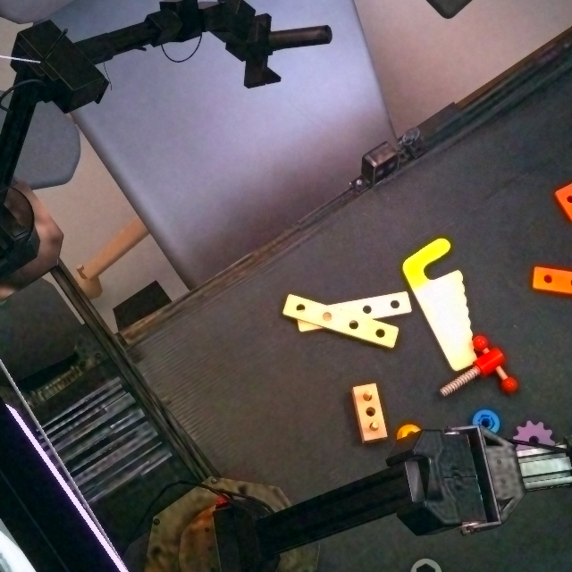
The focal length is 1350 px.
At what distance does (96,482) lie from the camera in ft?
5.525

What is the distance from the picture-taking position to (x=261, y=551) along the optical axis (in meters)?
1.450

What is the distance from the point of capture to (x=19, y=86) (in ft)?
4.731

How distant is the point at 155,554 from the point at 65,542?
125.2cm

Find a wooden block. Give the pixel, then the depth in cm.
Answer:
(373,434), 169.7 cm

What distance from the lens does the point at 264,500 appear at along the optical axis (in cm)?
164.5

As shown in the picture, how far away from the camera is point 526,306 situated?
1784mm

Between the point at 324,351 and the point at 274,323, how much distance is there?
7.5 cm

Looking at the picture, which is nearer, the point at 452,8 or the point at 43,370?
the point at 43,370

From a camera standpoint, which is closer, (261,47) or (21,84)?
(21,84)

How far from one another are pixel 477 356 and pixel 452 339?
4.0 cm

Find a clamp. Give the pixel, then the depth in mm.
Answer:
(490, 358), 1733 mm

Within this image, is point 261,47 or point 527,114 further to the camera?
point 527,114

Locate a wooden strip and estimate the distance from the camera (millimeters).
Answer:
(369,328), 1753 millimeters

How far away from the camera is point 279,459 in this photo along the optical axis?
5.587 ft

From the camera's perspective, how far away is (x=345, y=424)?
5.647 ft

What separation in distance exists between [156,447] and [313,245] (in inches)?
13.35

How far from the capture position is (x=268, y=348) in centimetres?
174.9

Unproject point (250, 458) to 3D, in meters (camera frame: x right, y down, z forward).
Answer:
(-0.044, 0.218, 1.701)

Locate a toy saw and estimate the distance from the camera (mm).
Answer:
(457, 339), 1758 mm

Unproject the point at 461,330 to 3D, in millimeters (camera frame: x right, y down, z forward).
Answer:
(229, 58, 1762)
